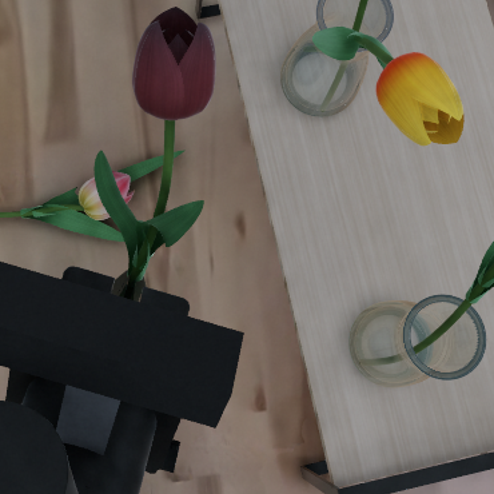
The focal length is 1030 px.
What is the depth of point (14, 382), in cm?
43.5
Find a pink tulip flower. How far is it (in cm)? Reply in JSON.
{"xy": [90, 224], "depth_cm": 86.6}
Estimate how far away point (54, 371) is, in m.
0.360
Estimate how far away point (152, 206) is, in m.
0.881
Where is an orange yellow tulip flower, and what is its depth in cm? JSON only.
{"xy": [406, 76], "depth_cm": 46.2}
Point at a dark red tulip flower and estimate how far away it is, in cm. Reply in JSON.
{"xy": [158, 80], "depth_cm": 42.5}
